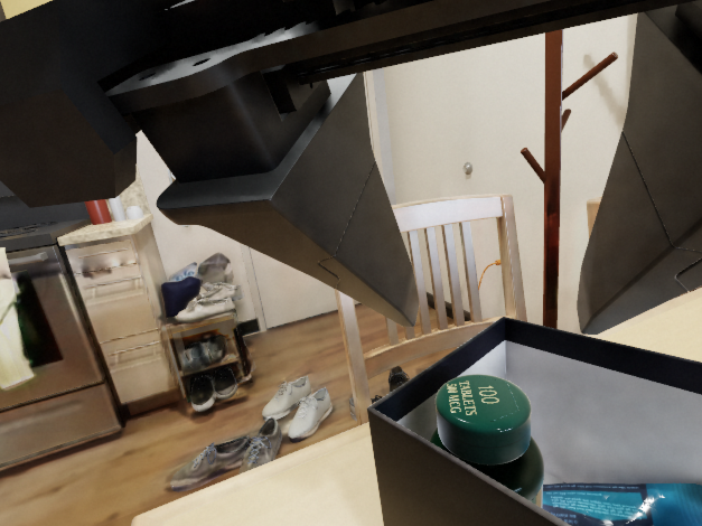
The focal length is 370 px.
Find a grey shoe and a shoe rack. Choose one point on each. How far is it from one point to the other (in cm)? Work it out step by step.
Grey shoe: at (205, 467), depth ≈ 126.7 cm
Shoe rack: at (221, 354), depth ≈ 180.7 cm
Offset in the image plane ≈ 31.2 cm
Depth offset = 180.7 - 126.7 = 54.0 cm
Total distance = sqrt(offset in the image plane^2 + depth offset^2) = sqrt(31.2^2 + 54.0^2) = 62.4 cm
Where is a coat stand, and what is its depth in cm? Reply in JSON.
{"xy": [551, 289], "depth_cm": 115.3}
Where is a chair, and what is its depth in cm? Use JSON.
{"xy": [387, 356], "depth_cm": 86.8}
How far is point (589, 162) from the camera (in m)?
1.284
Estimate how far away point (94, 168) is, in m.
0.064
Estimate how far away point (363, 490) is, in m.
0.253
